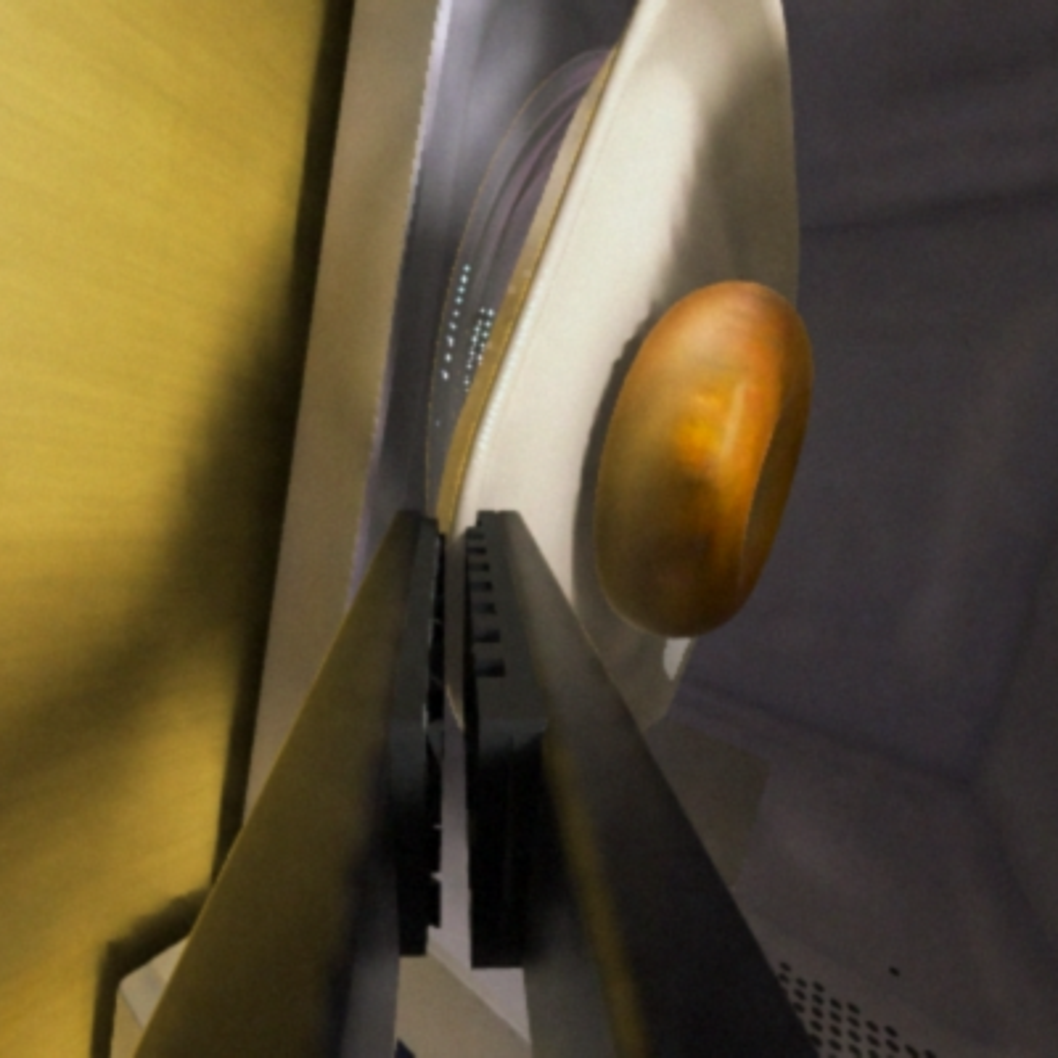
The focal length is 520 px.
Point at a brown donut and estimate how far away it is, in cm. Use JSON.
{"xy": [683, 546], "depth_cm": 9.5}
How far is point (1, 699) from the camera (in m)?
0.119
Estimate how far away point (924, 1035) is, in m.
0.117
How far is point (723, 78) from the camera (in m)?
0.099
